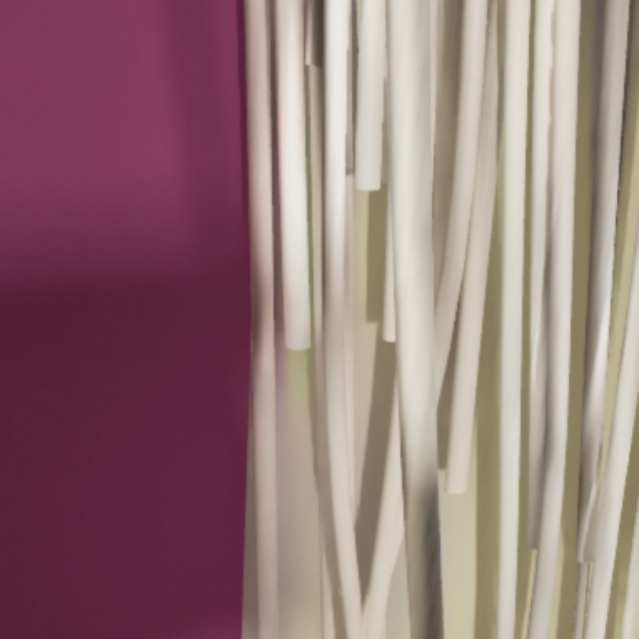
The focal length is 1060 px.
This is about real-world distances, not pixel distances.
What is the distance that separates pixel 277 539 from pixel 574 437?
4.9cm

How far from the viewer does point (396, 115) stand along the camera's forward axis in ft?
0.262

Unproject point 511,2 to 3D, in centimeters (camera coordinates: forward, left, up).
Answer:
(13.0, -2.3, 3.7)

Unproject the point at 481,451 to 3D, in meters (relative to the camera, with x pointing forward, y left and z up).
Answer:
(0.162, -0.025, -0.020)

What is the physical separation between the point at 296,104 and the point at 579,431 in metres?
0.066

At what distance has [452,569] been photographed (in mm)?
170

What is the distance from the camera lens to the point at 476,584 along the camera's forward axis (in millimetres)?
172

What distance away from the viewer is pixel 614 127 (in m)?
0.136

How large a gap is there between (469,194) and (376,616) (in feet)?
0.224

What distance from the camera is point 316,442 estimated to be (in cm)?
16.0

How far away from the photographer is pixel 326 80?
5.23 inches

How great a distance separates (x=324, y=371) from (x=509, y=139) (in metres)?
0.040

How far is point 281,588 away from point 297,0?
0.089 meters

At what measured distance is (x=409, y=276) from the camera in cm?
8.4

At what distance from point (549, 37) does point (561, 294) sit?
0.033 metres

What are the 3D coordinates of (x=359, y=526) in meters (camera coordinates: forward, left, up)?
(0.167, -0.006, -0.033)

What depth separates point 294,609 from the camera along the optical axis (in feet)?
0.562

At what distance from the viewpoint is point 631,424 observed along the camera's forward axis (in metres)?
0.150
